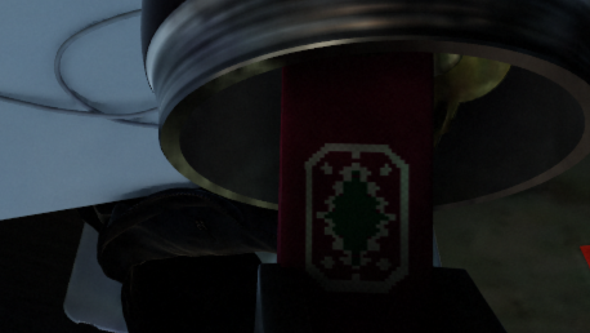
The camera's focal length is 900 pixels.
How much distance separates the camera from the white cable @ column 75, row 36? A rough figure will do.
55 centimetres
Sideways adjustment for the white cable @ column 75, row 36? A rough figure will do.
left: 11 centimetres
